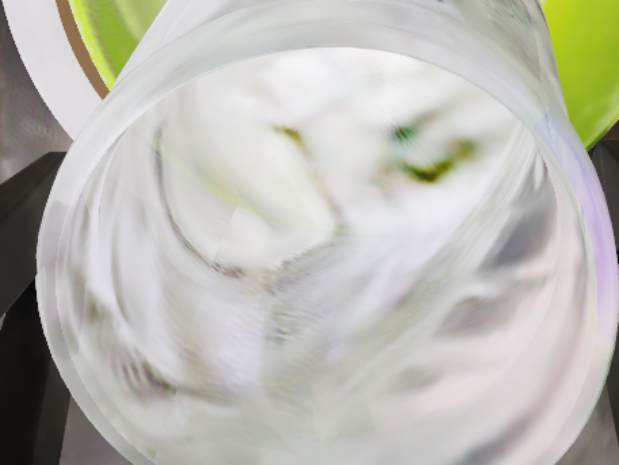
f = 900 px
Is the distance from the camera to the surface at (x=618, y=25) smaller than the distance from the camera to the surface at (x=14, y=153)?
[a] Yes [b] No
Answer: [a]
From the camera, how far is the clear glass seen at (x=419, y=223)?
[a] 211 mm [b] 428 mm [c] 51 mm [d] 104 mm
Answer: [a]
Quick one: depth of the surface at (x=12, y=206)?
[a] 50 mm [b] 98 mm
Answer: [b]
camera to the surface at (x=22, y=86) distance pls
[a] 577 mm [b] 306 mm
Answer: [b]
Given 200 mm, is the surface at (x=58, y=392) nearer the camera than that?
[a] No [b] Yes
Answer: [b]
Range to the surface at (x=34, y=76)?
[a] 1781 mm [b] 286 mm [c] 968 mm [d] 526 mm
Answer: [b]
